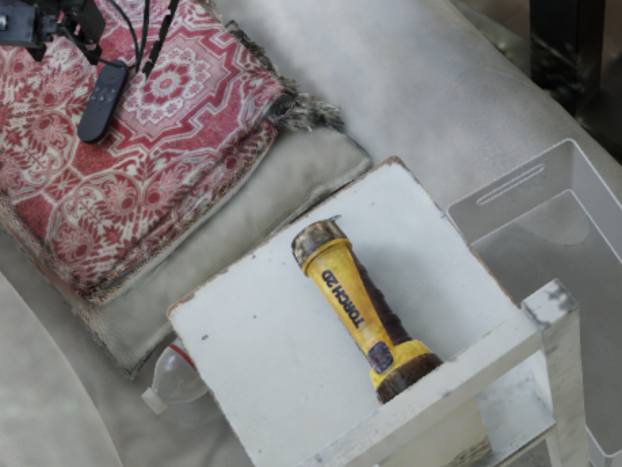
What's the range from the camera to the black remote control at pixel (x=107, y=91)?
1.52 meters
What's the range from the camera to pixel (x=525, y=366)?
1.12 meters
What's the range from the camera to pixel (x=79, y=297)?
1.49 meters
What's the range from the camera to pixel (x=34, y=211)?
1.49 meters
